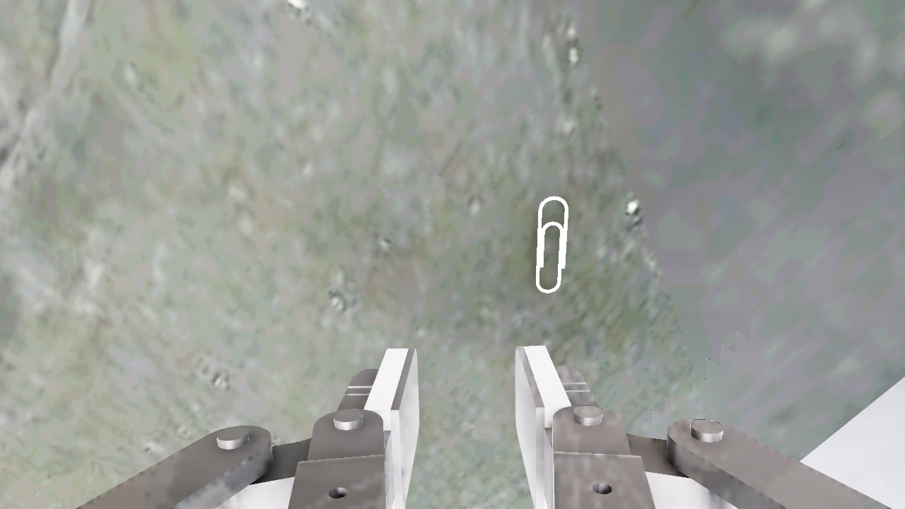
finger-to-point (729, 240) gap: 8.2cm.
gripper aim correction toward the paper clip near (539, 262): 2.0cm right, 2.6cm up.
three-part gripper move to point (78, 49): 9.1cm left, 7.9cm up, 1.5cm forward.
point (814, 389) horizontal side vs hand: Right.
point (814, 389) offset from the jaw tips along pointing direction: 4.2cm.
fingertips to the paper clip near (539, 262) along approach axis: 2.9cm.
